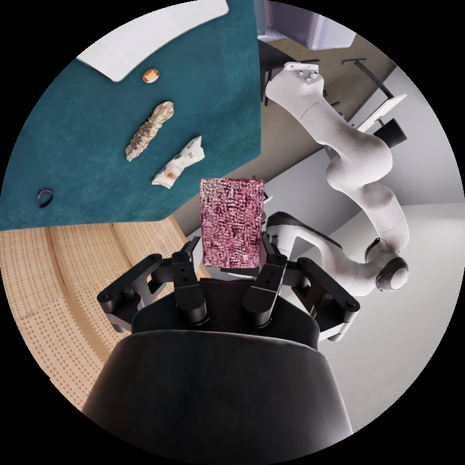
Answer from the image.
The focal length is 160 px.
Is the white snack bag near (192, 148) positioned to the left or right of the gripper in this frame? Left, as far as I can tell.
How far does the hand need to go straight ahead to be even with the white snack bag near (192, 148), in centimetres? Roughly 35.0 centimetres.
